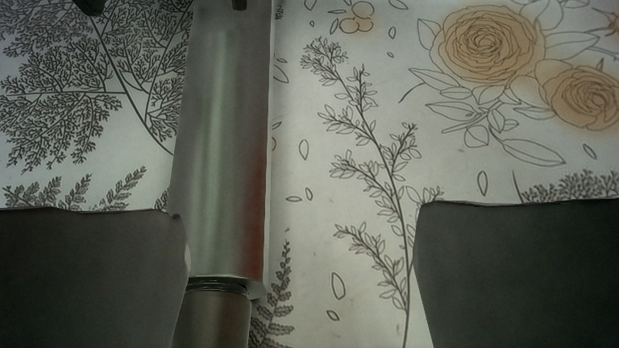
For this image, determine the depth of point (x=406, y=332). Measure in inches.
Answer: 6.3 inches
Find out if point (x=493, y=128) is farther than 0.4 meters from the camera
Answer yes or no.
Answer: no
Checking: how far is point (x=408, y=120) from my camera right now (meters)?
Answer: 0.194 meters
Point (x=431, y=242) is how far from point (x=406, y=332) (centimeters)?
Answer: 8.9 centimeters
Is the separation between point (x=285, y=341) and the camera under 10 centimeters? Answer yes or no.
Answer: no
